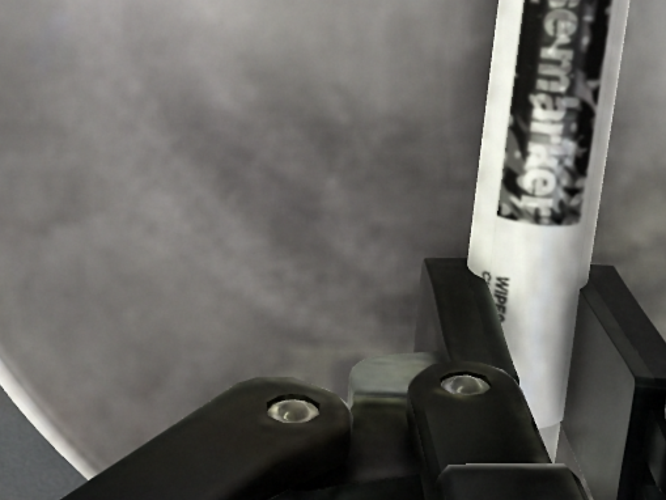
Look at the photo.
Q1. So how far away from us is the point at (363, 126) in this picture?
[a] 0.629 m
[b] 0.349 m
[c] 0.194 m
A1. c

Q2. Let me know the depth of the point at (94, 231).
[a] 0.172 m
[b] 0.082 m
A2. a

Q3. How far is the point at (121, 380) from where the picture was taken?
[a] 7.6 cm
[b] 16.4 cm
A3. b

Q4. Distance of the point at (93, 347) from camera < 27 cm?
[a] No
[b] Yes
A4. b

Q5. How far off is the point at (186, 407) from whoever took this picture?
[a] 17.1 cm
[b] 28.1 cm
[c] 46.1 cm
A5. a

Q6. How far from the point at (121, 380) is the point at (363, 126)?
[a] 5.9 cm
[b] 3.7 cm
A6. a

